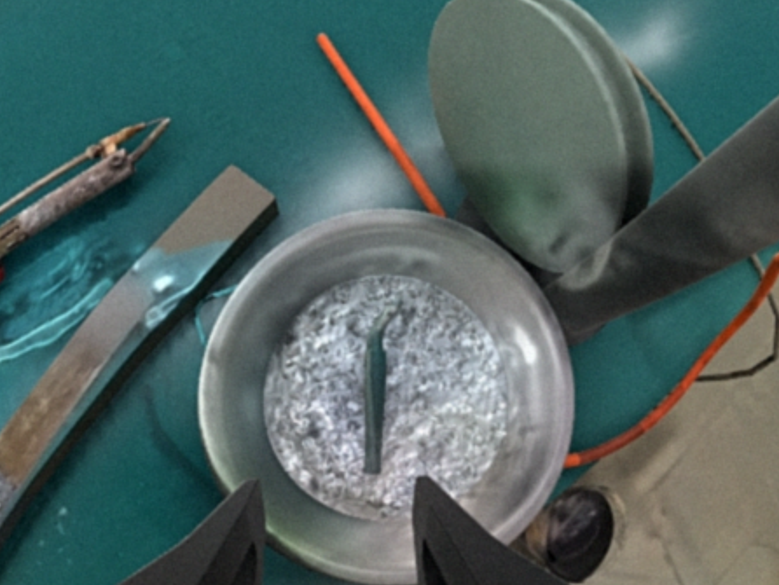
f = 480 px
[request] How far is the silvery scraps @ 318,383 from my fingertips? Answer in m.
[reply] 0.08
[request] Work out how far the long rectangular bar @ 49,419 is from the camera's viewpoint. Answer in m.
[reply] 0.17
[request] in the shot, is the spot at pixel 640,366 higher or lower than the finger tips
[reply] higher
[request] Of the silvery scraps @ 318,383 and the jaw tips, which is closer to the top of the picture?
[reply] the silvery scraps @ 318,383
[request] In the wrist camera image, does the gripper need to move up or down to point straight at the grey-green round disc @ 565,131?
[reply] up
